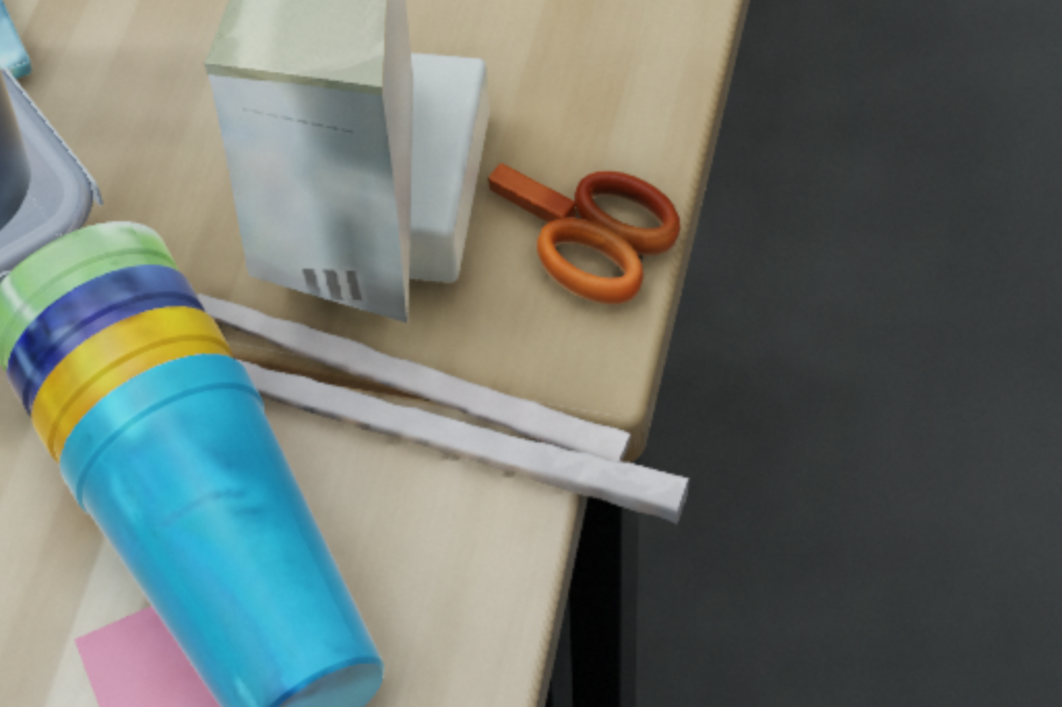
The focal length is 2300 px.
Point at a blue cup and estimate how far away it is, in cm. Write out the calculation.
Position in the image: (201, 459)
Edge pixels: (148, 601), (311, 510)
Span in pixels = sqrt((311 - 148)**2 + (601 - 510)**2) = 187 px
True span ~ 7.6 cm
Distance from the camera = focal length * true span / span in pixels = 2300 * 7.6 / 187 = 93.5 cm
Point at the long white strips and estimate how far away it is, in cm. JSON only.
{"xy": [244, 321], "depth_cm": 108.5}
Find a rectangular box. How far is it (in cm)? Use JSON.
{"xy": [284, 94], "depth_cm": 92.9}
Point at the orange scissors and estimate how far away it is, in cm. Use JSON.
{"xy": [550, 205], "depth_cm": 111.2}
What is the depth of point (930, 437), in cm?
211.5
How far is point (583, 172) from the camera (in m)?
1.140
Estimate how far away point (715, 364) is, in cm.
217.2
